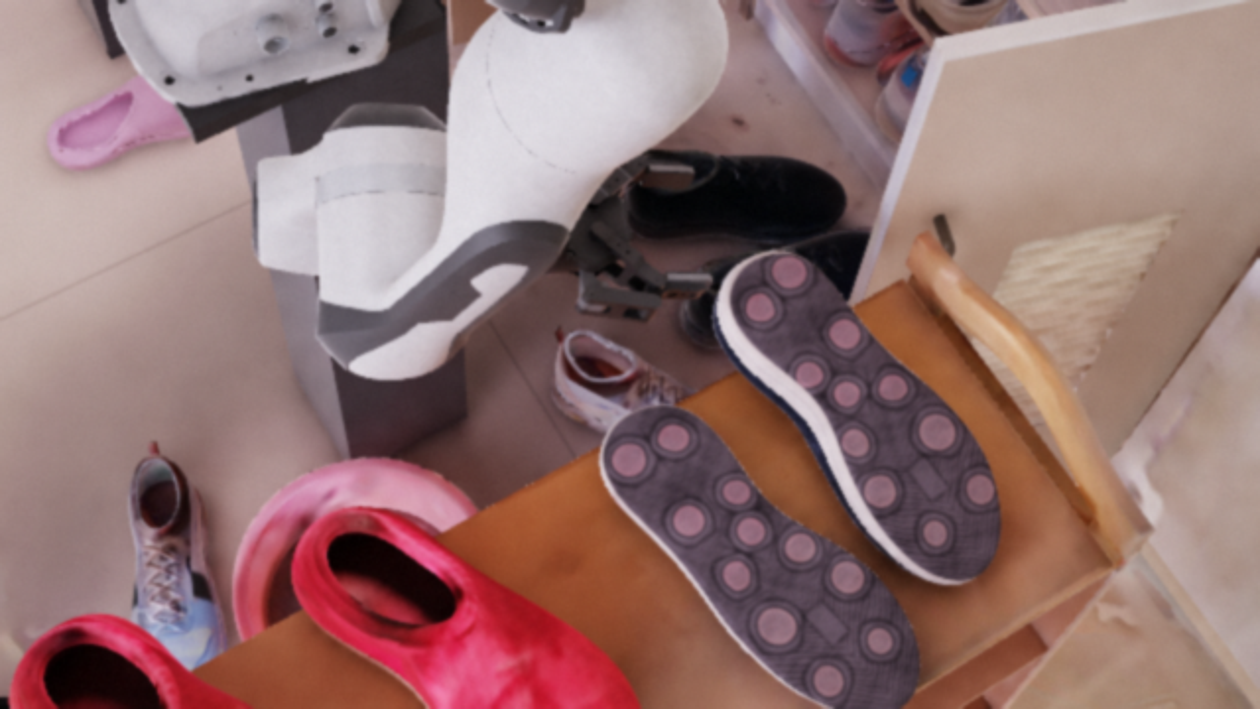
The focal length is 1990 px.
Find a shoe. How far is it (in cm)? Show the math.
Pixel: (867, 451)
Endpoints: (747, 260), (983, 571)
Apparent size = √((983 - 747)² + (571 - 260)²) = 390 px
Physical size ≈ 25.5 cm
Distance from the camera = focal length × physical size / apparent size = 1990 × 25.5 / 390 = 130.1 cm
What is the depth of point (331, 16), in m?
1.42
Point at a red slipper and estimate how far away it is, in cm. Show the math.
Pixel: (430, 593)
Endpoints: (421, 698), (497, 583)
Apparent size = √((497 - 421)² + (698 - 583)²) = 138 px
Physical size ≈ 8.3 cm
Distance from the camera = focal length × physical size / apparent size = 1990 × 8.3 / 138 = 119.7 cm
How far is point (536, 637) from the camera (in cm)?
120.9
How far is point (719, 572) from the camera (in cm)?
126.1
